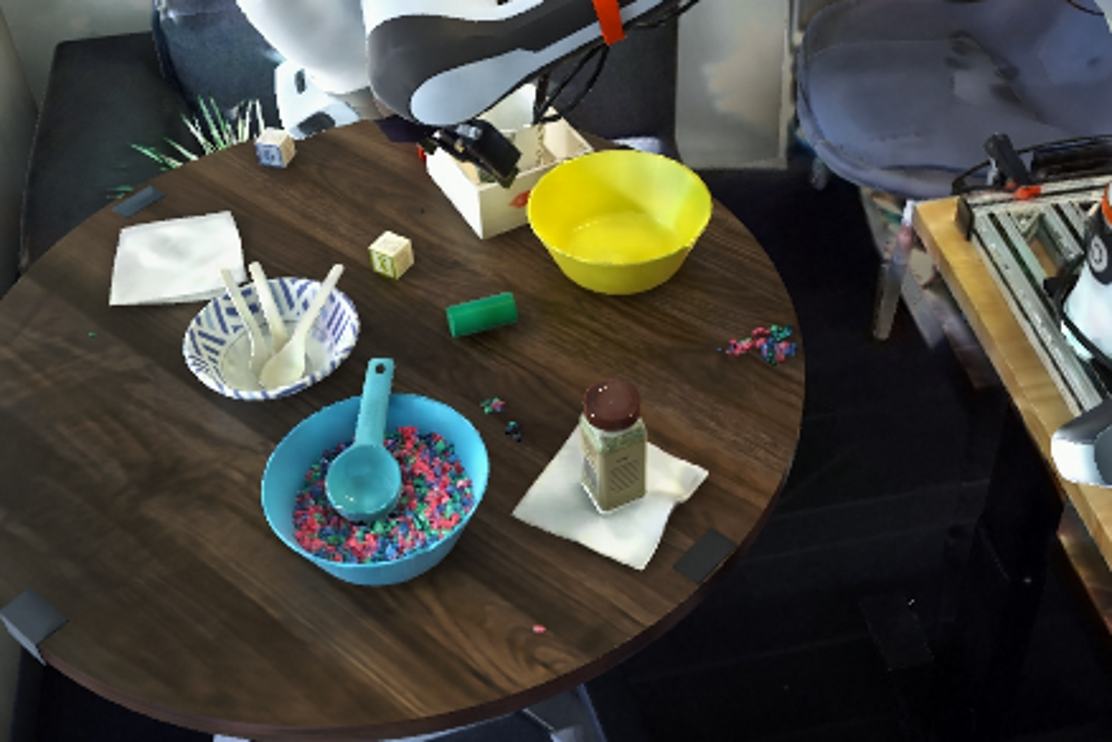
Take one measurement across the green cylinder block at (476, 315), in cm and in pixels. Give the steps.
Actual size: about 6.2 cm
Edge pixels: (449, 322), (515, 306)
Apparent size = sqrt((515 - 449)^2 + (322 - 306)^2) = 68 px
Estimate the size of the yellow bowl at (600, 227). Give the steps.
Actual size: about 16.9 cm
Edge pixels: (531, 222), (708, 222)
Apparent size = 708 - 531 = 177 px
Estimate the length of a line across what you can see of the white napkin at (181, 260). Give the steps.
Actual size: about 12.1 cm
Edge pixels: (114, 270), (240, 252)
Apparent size = sqrt((240 - 114)^2 + (270 - 252)^2) = 127 px
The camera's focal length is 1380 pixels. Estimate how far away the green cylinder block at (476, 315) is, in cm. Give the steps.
Depth = focal length * actual size / apparent size = 1380 * 6.2 / 68 = 125.8 cm
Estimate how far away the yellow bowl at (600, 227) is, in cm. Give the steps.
Depth = focal length * actual size / apparent size = 1380 * 16.9 / 177 = 131.8 cm
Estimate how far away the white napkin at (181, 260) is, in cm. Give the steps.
Depth = focal length * actual size / apparent size = 1380 * 12.1 / 127 = 131.5 cm
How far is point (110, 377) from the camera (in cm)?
125.4
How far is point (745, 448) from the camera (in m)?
1.169
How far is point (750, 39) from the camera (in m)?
2.997
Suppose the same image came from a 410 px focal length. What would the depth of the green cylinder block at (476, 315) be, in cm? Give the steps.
Depth = focal length * actual size / apparent size = 410 * 6.2 / 68 = 37.4 cm
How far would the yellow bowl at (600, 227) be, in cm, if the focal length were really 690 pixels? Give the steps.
Depth = focal length * actual size / apparent size = 690 * 16.9 / 177 = 65.9 cm
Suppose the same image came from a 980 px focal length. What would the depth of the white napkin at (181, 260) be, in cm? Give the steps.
Depth = focal length * actual size / apparent size = 980 * 12.1 / 127 = 93.4 cm
